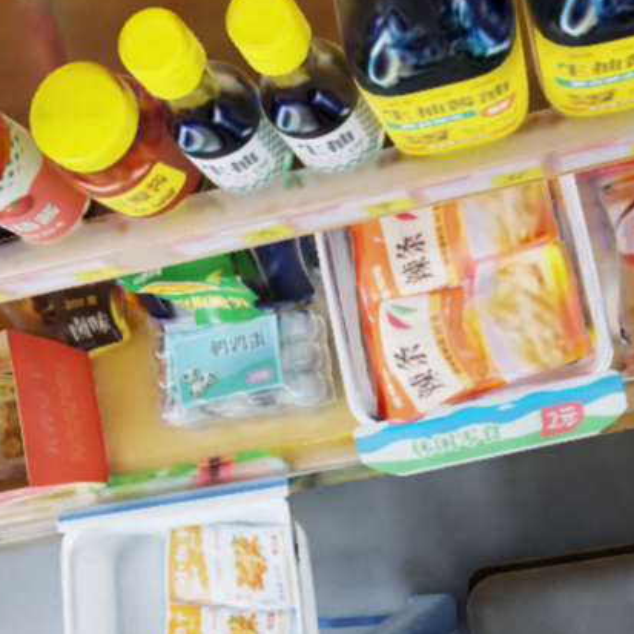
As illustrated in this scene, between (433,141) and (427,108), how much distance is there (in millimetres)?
46

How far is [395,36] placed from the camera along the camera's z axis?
1.400 ft

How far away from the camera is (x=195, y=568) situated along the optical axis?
0.904 metres

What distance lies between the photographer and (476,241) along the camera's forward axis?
2.566 feet

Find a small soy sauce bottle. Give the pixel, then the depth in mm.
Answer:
[154,51], 447 mm

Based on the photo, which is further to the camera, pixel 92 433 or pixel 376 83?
pixel 92 433

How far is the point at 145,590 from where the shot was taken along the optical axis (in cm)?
92.2

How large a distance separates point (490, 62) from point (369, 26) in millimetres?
57

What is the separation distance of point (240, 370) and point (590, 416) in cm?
29.2

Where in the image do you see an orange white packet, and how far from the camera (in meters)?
[243,559], 0.894 meters

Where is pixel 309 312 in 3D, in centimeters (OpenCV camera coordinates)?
(-0.6, -0.3, 83.6)

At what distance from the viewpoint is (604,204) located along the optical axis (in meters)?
0.815

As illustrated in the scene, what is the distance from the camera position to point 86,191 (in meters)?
0.535

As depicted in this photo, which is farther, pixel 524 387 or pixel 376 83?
pixel 524 387

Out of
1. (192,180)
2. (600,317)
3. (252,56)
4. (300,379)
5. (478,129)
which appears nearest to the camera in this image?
(252,56)

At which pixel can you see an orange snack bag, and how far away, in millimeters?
[422, 364], 771 millimeters

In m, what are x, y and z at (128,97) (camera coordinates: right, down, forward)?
(-0.093, -0.109, 0.508)

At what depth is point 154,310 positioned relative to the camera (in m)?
0.877

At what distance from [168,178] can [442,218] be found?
12.00 inches

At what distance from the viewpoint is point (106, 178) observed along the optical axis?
523 mm
